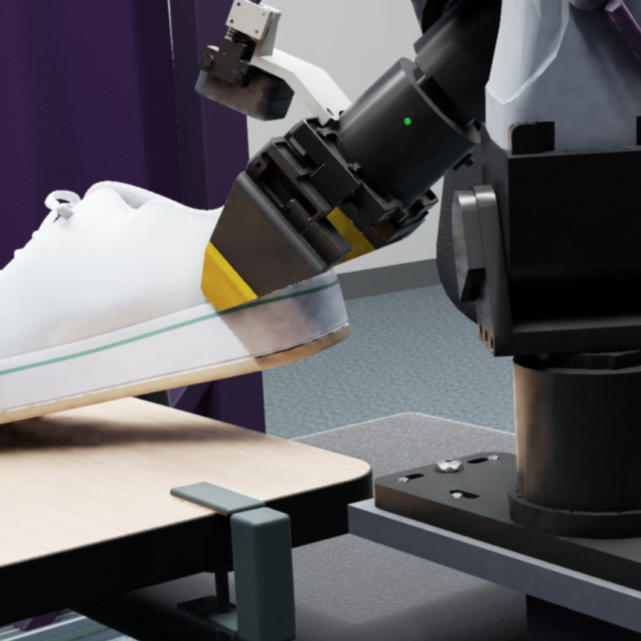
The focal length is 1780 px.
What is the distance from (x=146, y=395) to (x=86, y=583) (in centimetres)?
84.3

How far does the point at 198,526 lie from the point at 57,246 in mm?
192

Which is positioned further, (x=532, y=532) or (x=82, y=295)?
(x=82, y=295)

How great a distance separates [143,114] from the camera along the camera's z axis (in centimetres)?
253.4

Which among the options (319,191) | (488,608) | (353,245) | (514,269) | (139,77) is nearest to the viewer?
(514,269)

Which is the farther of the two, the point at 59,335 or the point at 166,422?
the point at 166,422

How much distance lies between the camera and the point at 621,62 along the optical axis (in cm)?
61.9

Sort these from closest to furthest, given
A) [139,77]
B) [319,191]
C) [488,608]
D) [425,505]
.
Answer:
1. [425,505]
2. [319,191]
3. [488,608]
4. [139,77]

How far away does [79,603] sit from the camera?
29.14 inches

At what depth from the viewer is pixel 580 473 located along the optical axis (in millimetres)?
629

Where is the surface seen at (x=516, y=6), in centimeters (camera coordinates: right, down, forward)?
(6.9, -11.1, 62.5)

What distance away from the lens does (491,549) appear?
0.655 metres

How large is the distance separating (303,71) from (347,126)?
0.040 metres

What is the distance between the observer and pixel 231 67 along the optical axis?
87.3 centimetres

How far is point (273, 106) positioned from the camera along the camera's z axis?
0.890 metres

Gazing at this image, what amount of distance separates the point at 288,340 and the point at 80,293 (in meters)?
0.107

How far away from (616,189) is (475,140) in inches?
9.54

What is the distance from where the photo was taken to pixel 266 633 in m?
0.761

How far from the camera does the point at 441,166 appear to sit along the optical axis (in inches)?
33.91

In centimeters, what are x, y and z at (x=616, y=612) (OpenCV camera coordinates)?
(9.9, 9.8, 60.6)

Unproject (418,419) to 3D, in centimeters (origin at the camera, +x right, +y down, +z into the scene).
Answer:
(8.8, 8.9, 161.7)

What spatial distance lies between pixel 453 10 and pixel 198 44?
1558mm

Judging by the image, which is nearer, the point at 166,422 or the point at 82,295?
the point at 82,295
